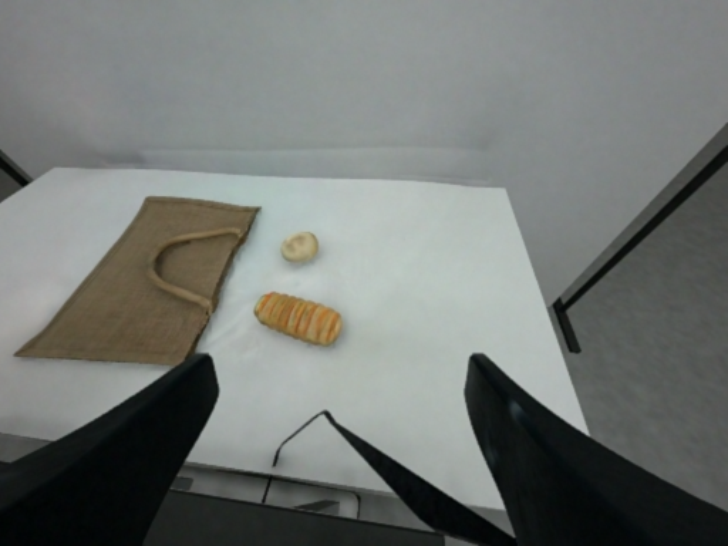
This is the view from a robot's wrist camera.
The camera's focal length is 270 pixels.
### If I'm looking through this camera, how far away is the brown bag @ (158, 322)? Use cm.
Approx. 45.5 cm

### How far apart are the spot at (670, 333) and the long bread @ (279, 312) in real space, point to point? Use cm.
Approx. 171.1 cm

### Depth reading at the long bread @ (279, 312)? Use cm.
Approx. 43.4 cm

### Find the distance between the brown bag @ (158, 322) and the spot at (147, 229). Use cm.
Approx. 27.3 cm

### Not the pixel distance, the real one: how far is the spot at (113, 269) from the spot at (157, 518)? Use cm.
Approx. 47.8 cm

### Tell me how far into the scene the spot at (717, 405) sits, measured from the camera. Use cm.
Approx. 103.2 cm

